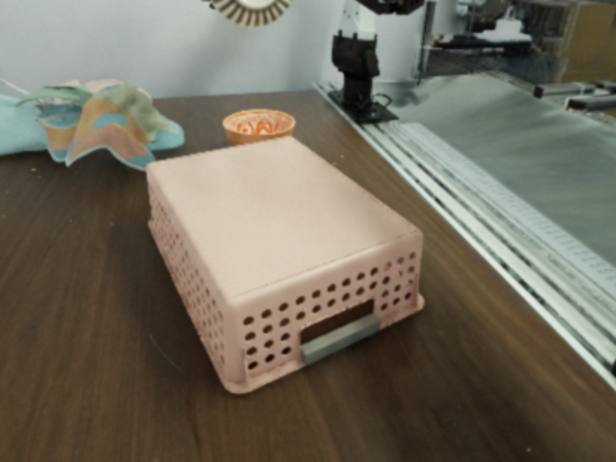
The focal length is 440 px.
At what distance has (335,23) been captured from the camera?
1040 millimetres

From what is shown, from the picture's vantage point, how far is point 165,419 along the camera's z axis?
348 millimetres

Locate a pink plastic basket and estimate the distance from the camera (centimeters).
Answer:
[280,248], 38.1 centimeters

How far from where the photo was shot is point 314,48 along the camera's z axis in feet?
3.48

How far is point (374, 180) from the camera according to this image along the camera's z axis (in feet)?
2.19

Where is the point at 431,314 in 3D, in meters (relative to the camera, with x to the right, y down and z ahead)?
(0.122, 0.079, 0.436)

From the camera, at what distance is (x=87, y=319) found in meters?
0.43

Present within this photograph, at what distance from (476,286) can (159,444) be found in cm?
32.9

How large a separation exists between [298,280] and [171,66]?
83.6 centimetres

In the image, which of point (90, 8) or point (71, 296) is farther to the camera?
point (90, 8)

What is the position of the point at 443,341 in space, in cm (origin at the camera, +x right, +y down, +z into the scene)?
(12.5, 9.8, 40.8)

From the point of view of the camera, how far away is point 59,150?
0.69 meters

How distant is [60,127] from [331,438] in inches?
24.81

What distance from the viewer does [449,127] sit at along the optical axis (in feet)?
2.79

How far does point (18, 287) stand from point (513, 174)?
2.214 ft

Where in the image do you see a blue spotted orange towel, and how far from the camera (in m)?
(109, 115), 0.620 m

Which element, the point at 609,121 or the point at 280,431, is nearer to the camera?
the point at 280,431

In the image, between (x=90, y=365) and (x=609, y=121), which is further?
(x=609, y=121)

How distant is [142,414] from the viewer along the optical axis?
0.35 meters
